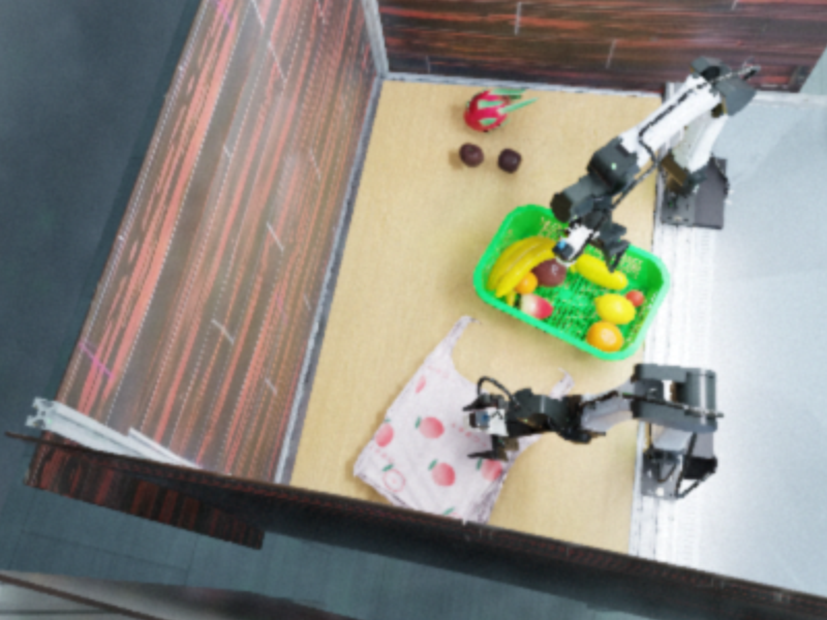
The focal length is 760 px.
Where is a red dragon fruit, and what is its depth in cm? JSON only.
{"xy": [486, 110], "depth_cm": 185.9}
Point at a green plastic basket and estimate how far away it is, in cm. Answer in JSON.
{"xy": [654, 269], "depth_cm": 163.9}
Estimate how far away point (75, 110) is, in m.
2.67
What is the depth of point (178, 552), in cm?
240.5
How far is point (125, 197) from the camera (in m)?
2.98
